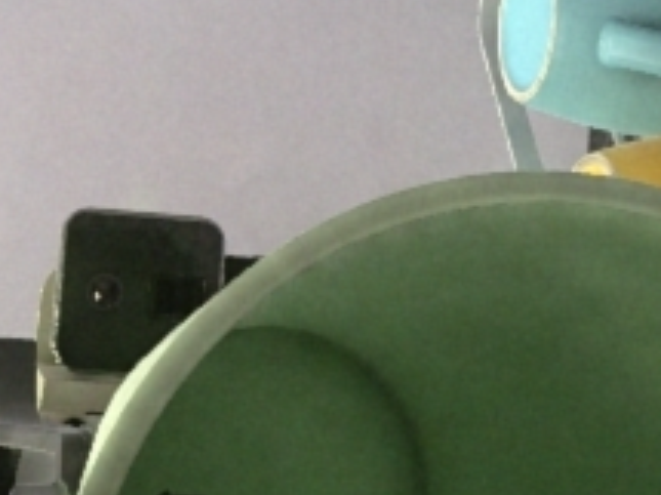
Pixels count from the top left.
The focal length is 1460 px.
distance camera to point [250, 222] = 80.4 cm
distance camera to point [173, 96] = 79.1 cm
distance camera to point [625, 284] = 16.0 cm
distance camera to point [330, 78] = 81.3 cm
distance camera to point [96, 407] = 35.5 cm
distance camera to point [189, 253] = 37.0 cm
